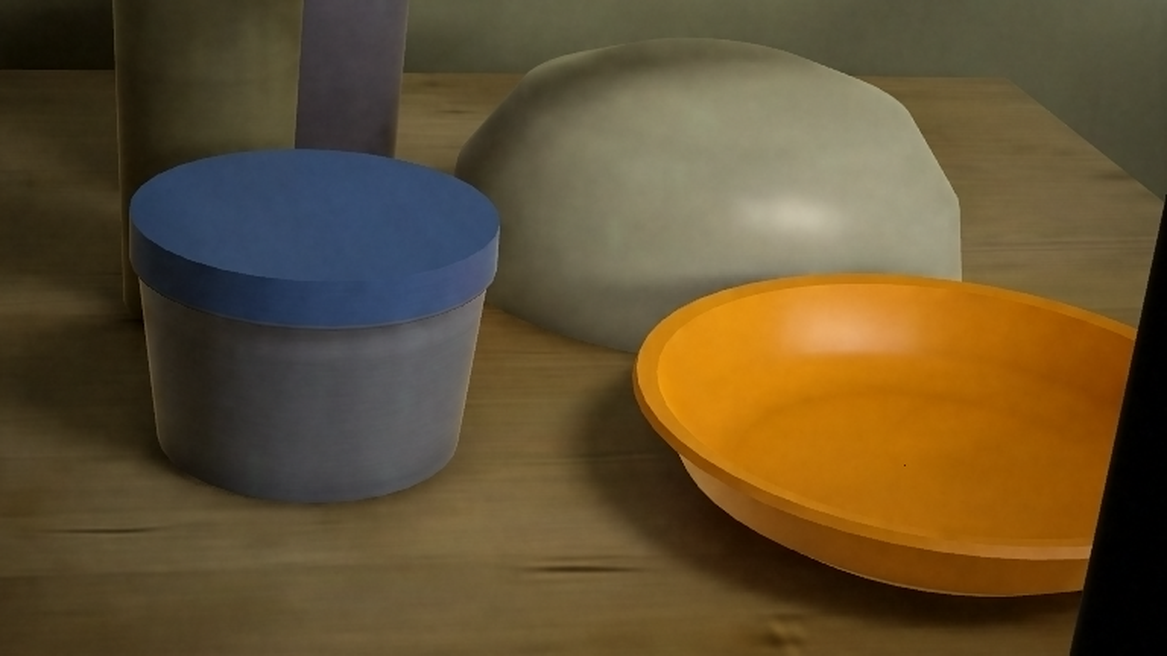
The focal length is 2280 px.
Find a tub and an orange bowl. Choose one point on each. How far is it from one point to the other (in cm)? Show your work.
Tub: at (319, 395), depth ≈ 61.5 cm
Orange bowl: at (752, 386), depth ≈ 70.5 cm
Gap across the image ≈ 12.4 cm
Depth gap = 70.5 − 61.5 = 9.0 cm
Distance = √(gap across the image² + depth gap²) = √(12.4² + 9.0²) = 15.3 cm
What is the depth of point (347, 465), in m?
0.63
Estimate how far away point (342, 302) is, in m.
0.60
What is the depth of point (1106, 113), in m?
1.12
